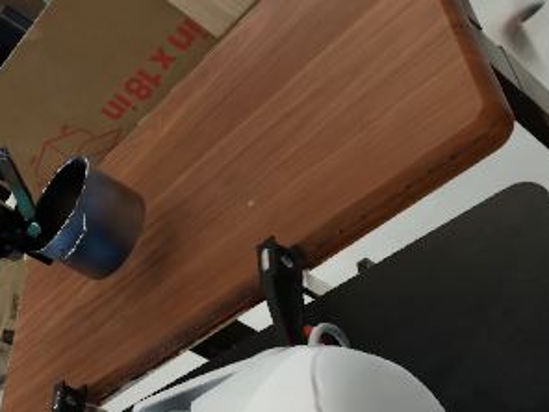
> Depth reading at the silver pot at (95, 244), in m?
~0.605 m.
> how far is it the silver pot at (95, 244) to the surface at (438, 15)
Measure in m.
~0.305 m.
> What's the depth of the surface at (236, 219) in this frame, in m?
~0.611 m.
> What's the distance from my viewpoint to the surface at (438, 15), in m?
~0.553 m.
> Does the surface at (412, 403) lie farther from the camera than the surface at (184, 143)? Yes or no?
No.
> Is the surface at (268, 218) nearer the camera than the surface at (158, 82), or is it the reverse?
The surface at (268, 218).
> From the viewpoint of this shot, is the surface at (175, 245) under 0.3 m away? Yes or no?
No.
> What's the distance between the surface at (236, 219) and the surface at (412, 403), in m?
~0.340 m.
